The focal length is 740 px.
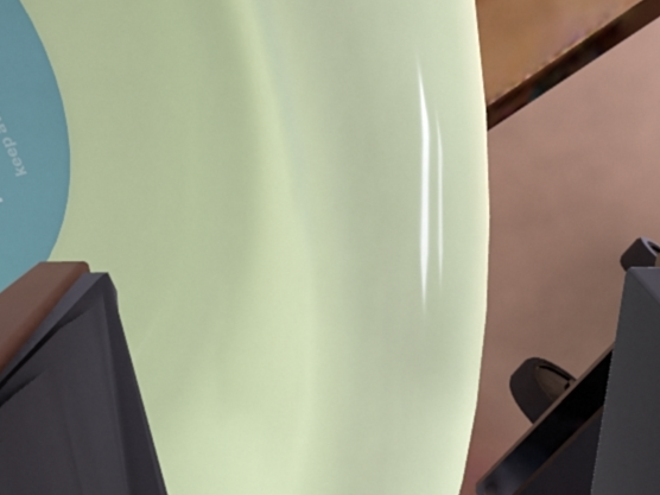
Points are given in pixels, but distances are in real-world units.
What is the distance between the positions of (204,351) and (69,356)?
0.16 meters

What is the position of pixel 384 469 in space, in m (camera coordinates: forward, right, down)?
(0.081, 0.006, 0.025)

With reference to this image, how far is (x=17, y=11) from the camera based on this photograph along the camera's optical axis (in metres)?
0.20

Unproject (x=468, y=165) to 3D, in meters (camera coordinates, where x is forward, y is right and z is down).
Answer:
(0.073, 0.013, -0.008)

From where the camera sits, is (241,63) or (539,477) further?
(539,477)

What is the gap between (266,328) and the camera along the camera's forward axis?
0.486ft

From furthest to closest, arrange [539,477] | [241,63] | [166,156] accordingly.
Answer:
1. [539,477]
2. [166,156]
3. [241,63]

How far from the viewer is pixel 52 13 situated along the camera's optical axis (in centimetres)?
20.2

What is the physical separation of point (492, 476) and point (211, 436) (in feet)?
2.90

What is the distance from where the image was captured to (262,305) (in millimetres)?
158

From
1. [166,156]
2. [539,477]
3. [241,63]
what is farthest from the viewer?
[539,477]

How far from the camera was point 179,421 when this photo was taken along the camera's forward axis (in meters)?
0.21

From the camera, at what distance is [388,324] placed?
75mm

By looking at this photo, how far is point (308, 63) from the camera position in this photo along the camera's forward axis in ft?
0.23

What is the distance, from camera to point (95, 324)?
59 millimetres

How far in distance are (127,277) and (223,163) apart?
0.05 metres

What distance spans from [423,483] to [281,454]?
0.112 feet

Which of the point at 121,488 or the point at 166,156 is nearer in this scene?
the point at 121,488

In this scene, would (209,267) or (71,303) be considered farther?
(209,267)

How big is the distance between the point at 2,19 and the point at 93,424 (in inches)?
6.94

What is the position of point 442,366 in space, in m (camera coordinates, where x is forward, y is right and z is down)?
(0.077, 0.012, 0.013)

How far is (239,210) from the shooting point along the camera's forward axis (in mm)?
196
